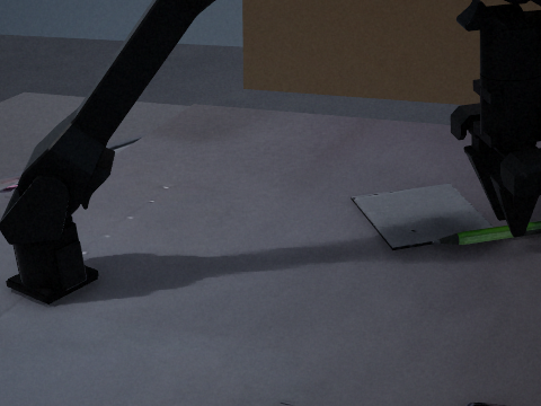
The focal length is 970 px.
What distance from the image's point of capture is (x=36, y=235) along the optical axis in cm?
86.8

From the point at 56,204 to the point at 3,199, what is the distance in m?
0.30

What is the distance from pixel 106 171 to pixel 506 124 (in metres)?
0.36

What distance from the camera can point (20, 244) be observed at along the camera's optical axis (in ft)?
2.92

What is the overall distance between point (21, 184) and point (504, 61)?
437mm

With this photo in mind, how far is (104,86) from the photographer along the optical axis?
841mm

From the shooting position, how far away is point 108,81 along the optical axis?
0.84 m

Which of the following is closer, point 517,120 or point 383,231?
point 517,120

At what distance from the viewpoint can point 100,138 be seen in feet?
2.82

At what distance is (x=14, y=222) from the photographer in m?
0.86

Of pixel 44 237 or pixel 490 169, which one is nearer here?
pixel 44 237

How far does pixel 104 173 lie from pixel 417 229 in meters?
0.32

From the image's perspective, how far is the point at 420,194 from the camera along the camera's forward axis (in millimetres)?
1051

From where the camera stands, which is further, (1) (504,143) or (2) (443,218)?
(2) (443,218)

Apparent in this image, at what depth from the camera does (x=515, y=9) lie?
2.779 feet

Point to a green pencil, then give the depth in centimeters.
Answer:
[476, 236], 93.5 centimeters

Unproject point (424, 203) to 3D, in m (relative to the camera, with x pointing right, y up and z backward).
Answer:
(0.163, -0.001, -1.028)

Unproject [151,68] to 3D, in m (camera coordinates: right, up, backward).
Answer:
(-0.102, 0.116, -0.838)
